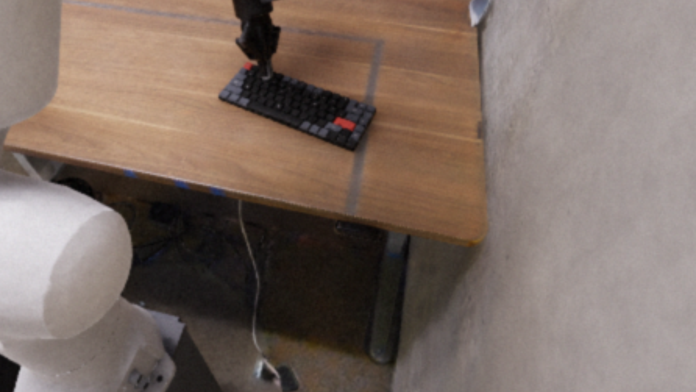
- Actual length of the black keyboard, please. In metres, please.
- 0.304 m.
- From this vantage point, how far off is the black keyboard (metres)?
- 0.906 m.
